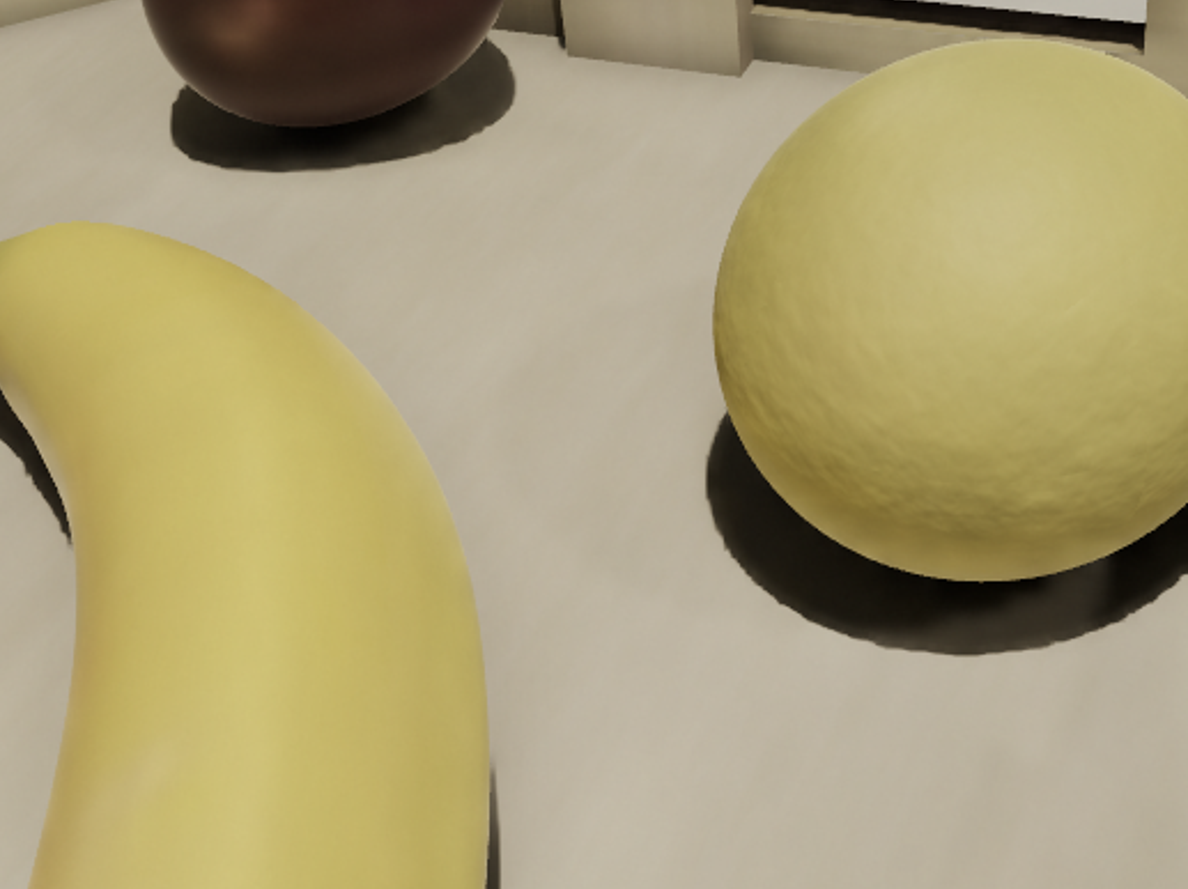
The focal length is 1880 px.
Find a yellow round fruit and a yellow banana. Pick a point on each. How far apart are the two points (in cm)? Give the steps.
Yellow round fruit: at (931, 210), depth ≈ 16.9 cm
Yellow banana: at (334, 593), depth ≈ 15.5 cm
Offset across the image ≈ 6.2 cm
Depth offset = 16.9 − 15.5 = 1.4 cm
Straight-line distance = √(offset across the image² + depth offset²) = √(6.2² + 1.4²) = 6.4 cm
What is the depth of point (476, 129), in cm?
28.4
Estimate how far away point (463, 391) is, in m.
0.233
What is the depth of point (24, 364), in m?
0.204
